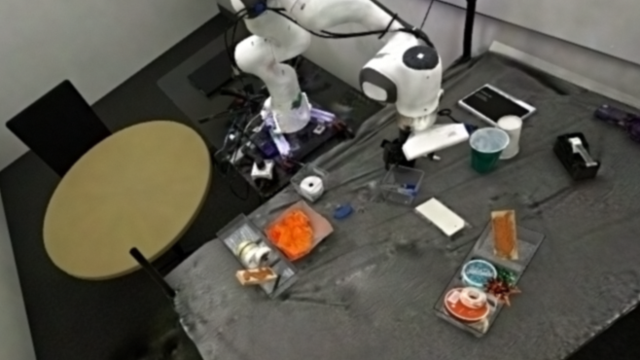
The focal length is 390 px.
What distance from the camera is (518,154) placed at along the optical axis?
4.841ft

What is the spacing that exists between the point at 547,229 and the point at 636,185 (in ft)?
0.835

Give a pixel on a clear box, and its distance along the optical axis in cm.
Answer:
(528, 246), 126.4 cm

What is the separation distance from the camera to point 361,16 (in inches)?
41.02

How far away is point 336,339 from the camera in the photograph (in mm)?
1145

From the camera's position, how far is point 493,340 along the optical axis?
1113mm

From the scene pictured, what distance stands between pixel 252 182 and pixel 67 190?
102.5 cm

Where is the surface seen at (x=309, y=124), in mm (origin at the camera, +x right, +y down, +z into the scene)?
(-80, -215, 1707)

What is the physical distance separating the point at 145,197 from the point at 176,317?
799 mm

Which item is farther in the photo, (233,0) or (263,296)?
(263,296)

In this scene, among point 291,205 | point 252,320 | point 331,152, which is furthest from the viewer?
point 331,152

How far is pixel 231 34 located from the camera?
90.59 inches

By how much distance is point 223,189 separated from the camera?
2553 mm

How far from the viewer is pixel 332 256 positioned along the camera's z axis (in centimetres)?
131.8

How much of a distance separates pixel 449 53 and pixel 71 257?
74.14 inches

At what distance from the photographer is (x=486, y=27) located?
1774 millimetres

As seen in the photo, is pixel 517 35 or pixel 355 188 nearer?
pixel 355 188

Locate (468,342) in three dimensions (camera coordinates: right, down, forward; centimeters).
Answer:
(36.1, 44.1, 111.3)

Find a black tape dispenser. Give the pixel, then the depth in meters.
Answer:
(578, 145), 1.384 meters
